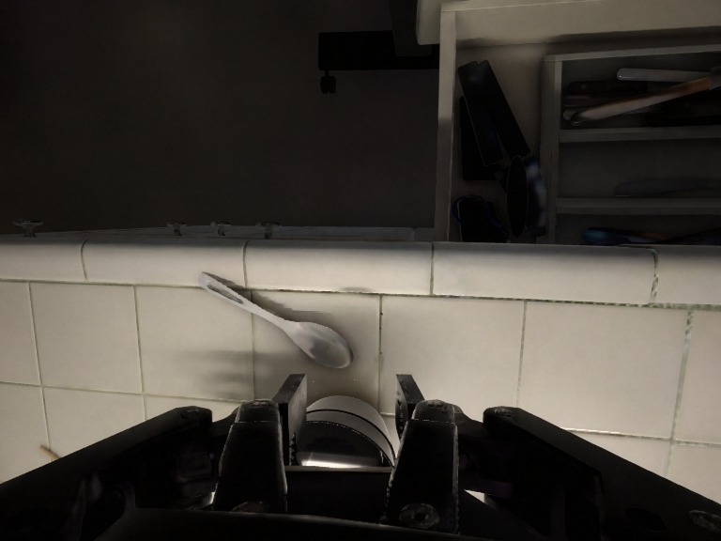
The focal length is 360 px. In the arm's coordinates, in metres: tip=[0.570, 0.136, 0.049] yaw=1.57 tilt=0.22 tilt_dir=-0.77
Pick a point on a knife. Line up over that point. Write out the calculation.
Knife: pixel (593, 115)
Going straight down, the gripper lands at: (382, 312)
Gap right in the image ≈ 0.212 m
Gap up in the image ≈ 0.186 m
Image right, in the arm's axes = (cos(yaw), sin(yaw)) = (cos(1.57), sin(1.57)) = (0.001, 1.000)
Image up, in the arm's axes = (-sin(yaw), cos(yaw)) = (-1.000, 0.001)
Move = gap right × image right + gap up × image up = 0.212 × (0.001, 1.000) + 0.186 × (-1.000, 0.001) = (-0.186, 0.212) m
Target = tip + move = (0.570, 0.136) + (-0.186, 0.212) = (0.384, 0.348) m
Distance to move = √((-0.186)² + 0.212²) = 0.282 m
Lined up before moving (within 0.02 m)? 0.282 ≥ 0.02, so no
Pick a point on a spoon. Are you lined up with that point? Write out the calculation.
Spoon: pixel (314, 347)
Going straight down, the gripper lands at: (382, 312)
Gap right in the image ≈ -0.057 m
Gap up in the image ≈ -0.031 m
Image right, in the arm's axes = (cos(yaw), sin(yaw)) = (cos(1.57), sin(1.57)) = (0.001, 1.000)
Image up, in the arm's axes = (-sin(yaw), cos(yaw)) = (-1.000, 0.001)
Move = gap right × image right + gap up × image up = -0.057 × (0.001, 1.000) + (-0.031) × (-1.000, 0.001) = (0.031, -0.057) m
Target = tip + move = (0.570, 0.136) + (0.031, -0.057) = (0.601, 0.079) m
Distance to move = √(0.031² + (-0.057)²) = 0.065 m
Lined up (within 0.02 m)? 0.065 ≥ 0.02, so no
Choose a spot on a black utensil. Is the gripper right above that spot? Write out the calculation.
Black utensil: pixel (529, 179)
Going straight down, the gripper lands at: (382, 312)
Gap right in the image ≈ 0.149 m
Gap up in the image ≈ 0.118 m
Image right, in the arm's axes = (cos(yaw), sin(yaw)) = (cos(1.57), sin(1.57)) = (0.001, 1.000)
Image up, in the arm's axes = (-sin(yaw), cos(yaw)) = (-1.000, 0.001)
Move = gap right × image right + gap up × image up = 0.149 × (0.001, 1.000) + 0.118 × (-1.000, 0.001) = (-0.118, 0.149) m
Target = tip + move = (0.570, 0.136) + (-0.118, 0.149) = (0.452, 0.285) m
Distance to move = √((-0.118)² + 0.149²) = 0.190 m
Lined up (within 0.02 m)? 0.190 ≥ 0.02, so no
